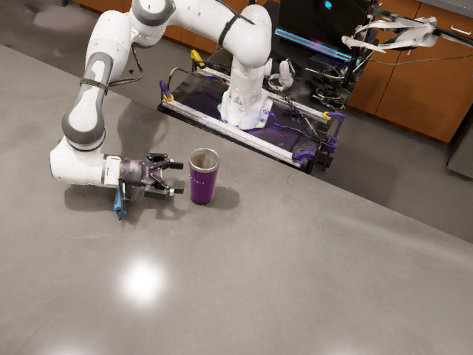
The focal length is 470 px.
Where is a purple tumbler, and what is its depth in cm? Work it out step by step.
Position in the image: (199, 181)
Endpoints: (204, 147), (204, 204)
Size in pixels = 204 - 147 = 57 px
Actual size ≈ 16.8 cm
Depth = focal length × actual size / size in pixels = 470 × 16.8 / 57 = 138.5 cm
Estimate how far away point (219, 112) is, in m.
1.75
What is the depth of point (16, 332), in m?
1.05
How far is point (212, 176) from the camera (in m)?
1.27
